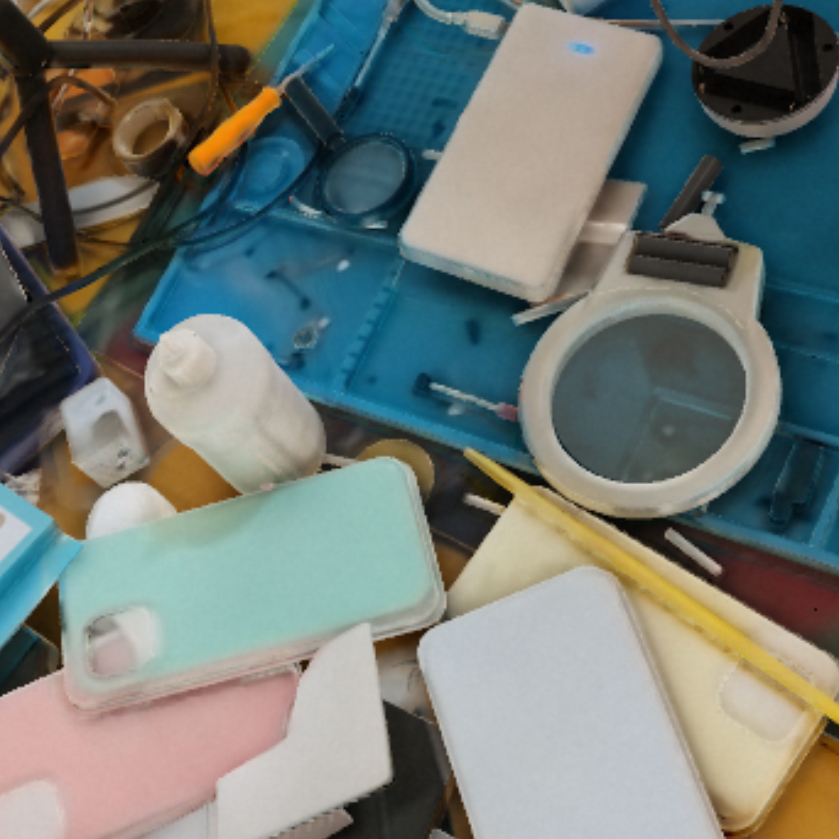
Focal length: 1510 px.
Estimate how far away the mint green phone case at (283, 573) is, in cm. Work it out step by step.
Actual size ≈ 17.5 cm
Edges: (61, 632), (429, 535)
Size in pixels = √((429 - 61)² + (632 - 535)²) = 381 px
Distance from the camera = focal length × actual size / size in pixels = 1510 × 17.5 / 381 = 69.4 cm
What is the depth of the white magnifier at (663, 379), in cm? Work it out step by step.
Actual size ≈ 13.7 cm
Edges: (570, 500), (762, 253)
Size in pixels = √((762 - 570)² + (500 - 253)²) = 313 px
Distance from the camera = focal length × actual size / size in pixels = 1510 × 13.7 / 313 = 66.1 cm
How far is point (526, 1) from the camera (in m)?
0.807
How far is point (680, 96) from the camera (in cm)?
74.1
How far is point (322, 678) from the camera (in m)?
0.638
